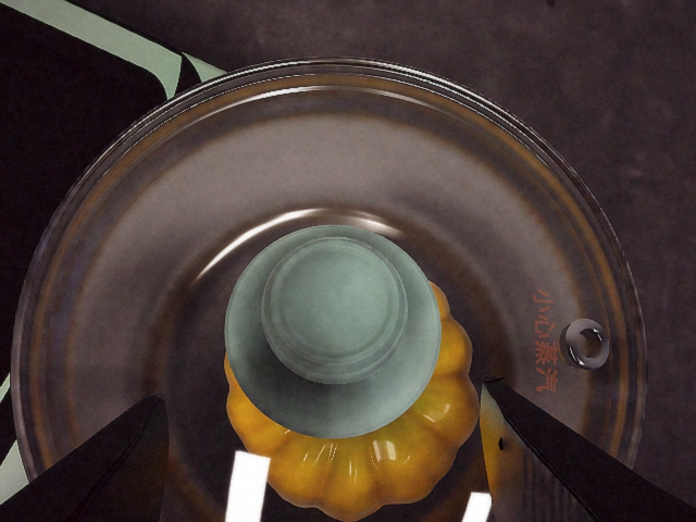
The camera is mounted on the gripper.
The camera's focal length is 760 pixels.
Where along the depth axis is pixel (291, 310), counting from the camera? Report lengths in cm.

around 14.8 cm

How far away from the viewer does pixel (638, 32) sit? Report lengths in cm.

around 38.5 cm

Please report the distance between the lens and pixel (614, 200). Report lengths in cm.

around 35.9 cm

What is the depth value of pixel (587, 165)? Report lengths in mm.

around 364 mm

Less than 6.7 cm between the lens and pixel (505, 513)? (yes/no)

no

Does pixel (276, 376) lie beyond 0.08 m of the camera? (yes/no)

yes

